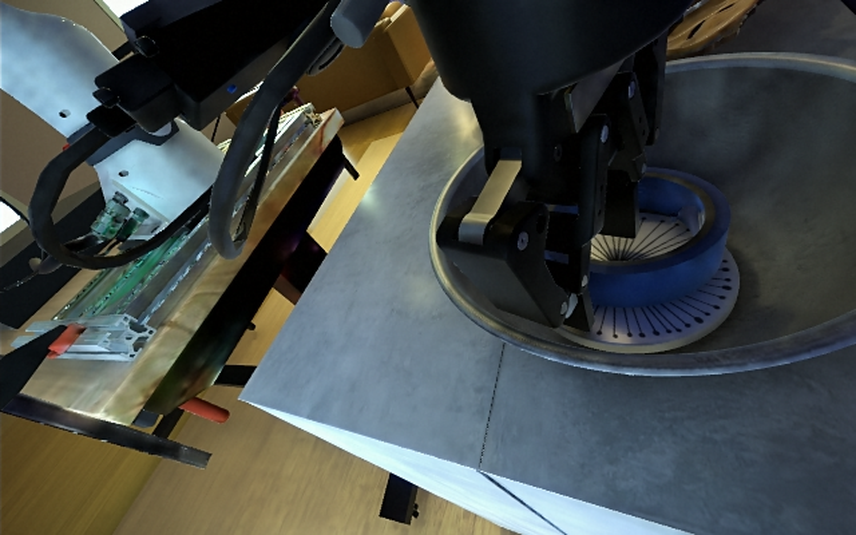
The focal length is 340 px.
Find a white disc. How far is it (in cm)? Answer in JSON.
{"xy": [626, 335], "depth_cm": 16.5}
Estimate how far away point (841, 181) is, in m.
0.147
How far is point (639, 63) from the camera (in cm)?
14.6
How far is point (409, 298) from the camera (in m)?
0.278
